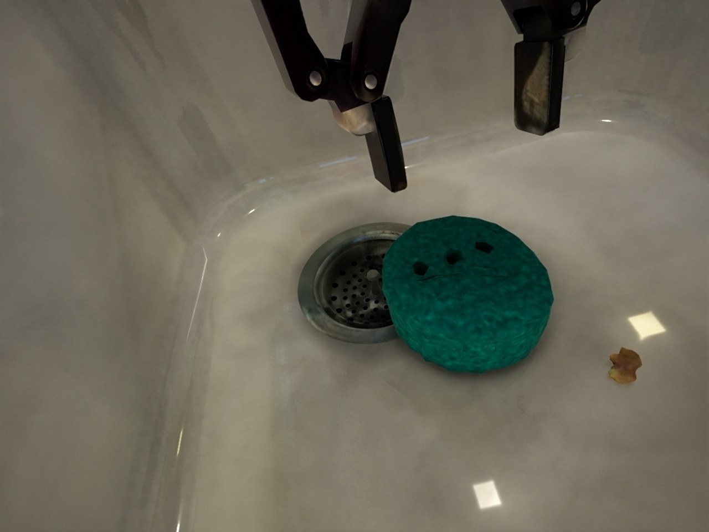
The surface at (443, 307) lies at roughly 0.176 m from the camera.
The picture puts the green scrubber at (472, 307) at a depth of 0.174 m.
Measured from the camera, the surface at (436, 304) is 0.178 m away.
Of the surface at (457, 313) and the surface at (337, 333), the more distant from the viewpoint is the surface at (337, 333).
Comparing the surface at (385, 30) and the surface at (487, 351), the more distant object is the surface at (487, 351).
